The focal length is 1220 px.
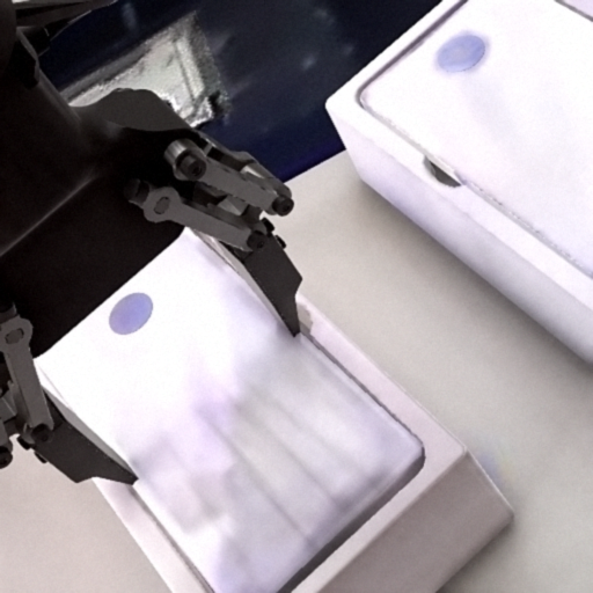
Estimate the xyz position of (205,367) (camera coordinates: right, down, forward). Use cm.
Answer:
(-3.1, 2.5, 42.3)

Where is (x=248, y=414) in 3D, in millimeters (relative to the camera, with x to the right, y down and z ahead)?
(-16, 39, 404)

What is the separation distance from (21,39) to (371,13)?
30.8 centimetres

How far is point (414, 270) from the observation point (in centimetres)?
47.1

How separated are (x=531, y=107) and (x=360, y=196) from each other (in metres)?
0.10

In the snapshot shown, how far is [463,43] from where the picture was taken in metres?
0.46

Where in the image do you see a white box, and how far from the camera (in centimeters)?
[509,250], 40.3 centimeters

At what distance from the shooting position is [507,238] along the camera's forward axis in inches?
15.85

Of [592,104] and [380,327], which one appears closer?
[592,104]

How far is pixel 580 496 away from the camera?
1.284 ft

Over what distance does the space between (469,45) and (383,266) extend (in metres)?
0.09

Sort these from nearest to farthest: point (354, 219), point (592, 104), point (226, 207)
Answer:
point (226, 207) → point (592, 104) → point (354, 219)

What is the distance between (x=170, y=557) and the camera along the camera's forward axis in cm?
38.5

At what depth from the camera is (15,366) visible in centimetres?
32.8

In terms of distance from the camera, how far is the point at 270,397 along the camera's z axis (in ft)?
1.32

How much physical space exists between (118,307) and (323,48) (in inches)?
7.09

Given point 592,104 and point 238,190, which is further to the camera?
point 592,104

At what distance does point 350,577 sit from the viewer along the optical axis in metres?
0.36
